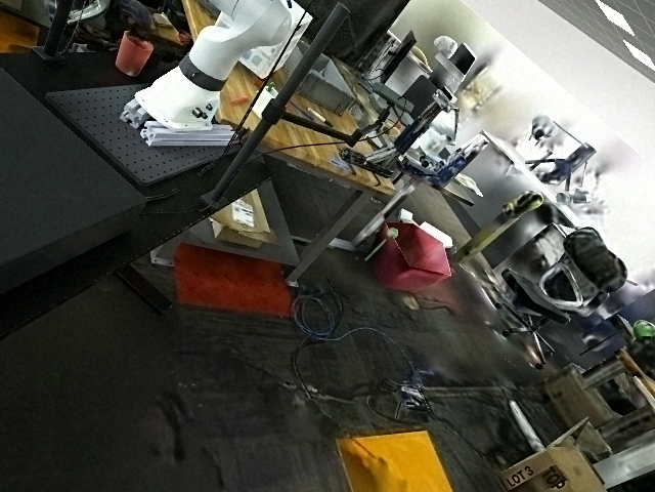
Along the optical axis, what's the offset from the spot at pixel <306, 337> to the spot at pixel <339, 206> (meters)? 1.18 meters
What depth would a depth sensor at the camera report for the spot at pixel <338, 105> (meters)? 2.24 meters
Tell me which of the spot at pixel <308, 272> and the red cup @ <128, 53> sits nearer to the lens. The red cup @ <128, 53>
